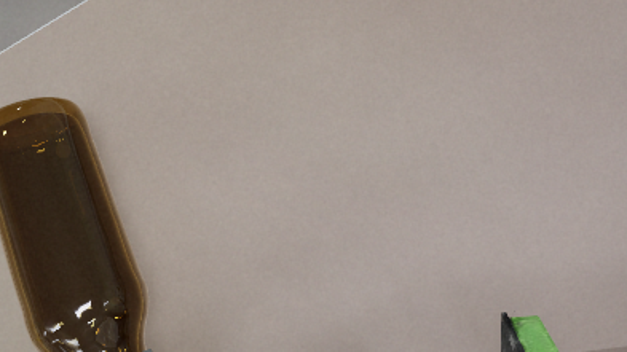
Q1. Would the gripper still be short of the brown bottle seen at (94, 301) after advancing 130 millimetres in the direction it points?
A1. No.

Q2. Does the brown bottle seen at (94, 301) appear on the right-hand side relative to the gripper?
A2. No.

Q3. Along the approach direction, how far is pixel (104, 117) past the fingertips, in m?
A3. 0.180 metres.

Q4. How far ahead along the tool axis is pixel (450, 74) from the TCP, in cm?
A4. 16.3 centimetres.

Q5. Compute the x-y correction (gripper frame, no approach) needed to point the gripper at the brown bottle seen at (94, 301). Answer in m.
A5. 0.094 metres to the left, 0.048 metres down.

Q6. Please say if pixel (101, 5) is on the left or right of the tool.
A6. Left.

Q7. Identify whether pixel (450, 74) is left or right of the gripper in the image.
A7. Right.

